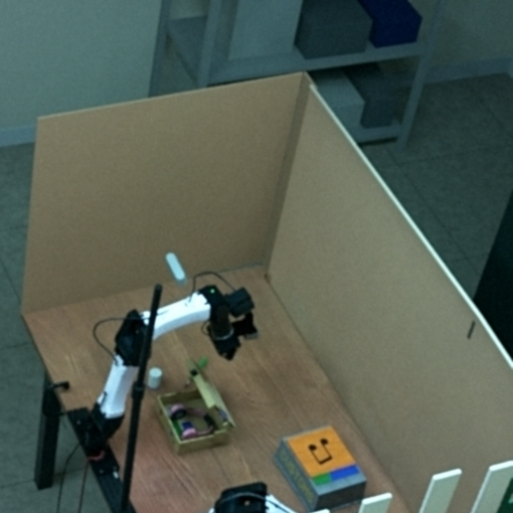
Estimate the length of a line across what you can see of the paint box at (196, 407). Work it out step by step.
Physical size ≈ 18.1 cm
Endpoints: (162, 425), (219, 396)
Apparent size = √((219 − 162)² + (425 − 396)²) = 64 px
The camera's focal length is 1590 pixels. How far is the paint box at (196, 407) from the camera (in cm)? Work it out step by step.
Distance from the camera = focal length × physical size ÷ apparent size = 1590 × 18.1 ÷ 64 = 449.7 cm
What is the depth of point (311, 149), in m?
4.574
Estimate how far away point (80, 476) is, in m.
5.302
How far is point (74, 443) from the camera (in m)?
5.401
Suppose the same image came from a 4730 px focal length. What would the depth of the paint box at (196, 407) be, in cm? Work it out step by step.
Distance from the camera = focal length × physical size ÷ apparent size = 4730 × 18.1 ÷ 64 = 1337.7 cm
